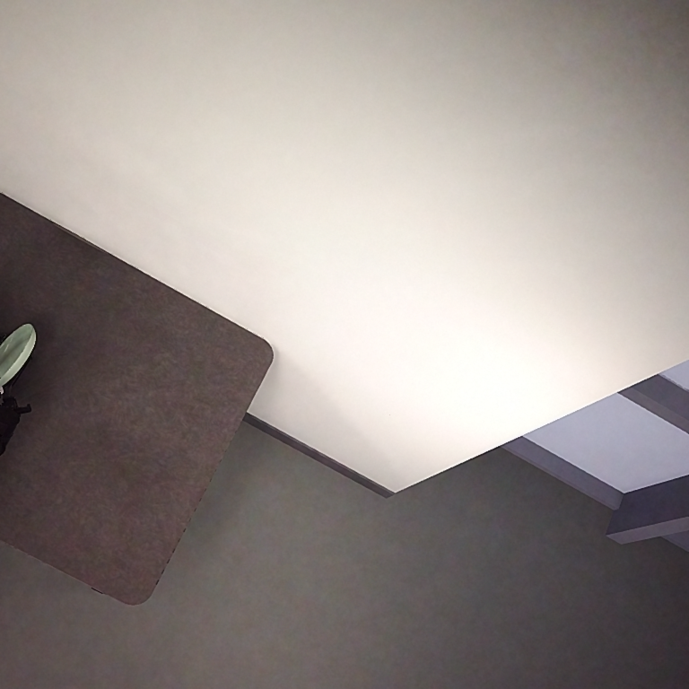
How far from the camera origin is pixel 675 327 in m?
2.032

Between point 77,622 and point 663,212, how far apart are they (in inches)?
90.96

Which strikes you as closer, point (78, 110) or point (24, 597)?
point (78, 110)

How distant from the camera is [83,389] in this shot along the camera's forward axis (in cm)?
276.6

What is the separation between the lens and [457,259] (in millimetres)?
2157

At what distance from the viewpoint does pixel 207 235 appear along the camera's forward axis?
2546 mm

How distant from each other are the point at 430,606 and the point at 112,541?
1.364m

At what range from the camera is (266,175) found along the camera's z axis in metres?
2.190

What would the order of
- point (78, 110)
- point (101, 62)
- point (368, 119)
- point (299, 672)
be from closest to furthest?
point (368, 119) < point (101, 62) < point (78, 110) < point (299, 672)

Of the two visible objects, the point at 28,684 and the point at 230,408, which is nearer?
the point at 230,408

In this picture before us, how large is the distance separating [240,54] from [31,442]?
125.9cm

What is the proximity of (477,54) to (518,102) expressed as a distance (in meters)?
0.107

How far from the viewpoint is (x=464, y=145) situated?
5.986ft

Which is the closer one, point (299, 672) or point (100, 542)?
point (100, 542)

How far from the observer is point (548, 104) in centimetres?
164.6

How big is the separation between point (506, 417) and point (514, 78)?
124.9 centimetres

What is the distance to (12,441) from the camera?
267.7 centimetres

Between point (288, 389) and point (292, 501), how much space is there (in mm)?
557

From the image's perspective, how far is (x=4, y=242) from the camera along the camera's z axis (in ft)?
9.222

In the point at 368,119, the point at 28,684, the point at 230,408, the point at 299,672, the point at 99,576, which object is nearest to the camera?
the point at 368,119

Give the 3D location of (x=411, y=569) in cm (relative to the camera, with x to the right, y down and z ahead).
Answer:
(22.7, 76.2, 367.8)

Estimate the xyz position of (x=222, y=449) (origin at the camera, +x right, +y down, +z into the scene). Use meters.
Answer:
(-0.317, 0.273, 2.830)

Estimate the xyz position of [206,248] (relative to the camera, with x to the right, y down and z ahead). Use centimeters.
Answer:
(-33.2, -23.0, 261.3)
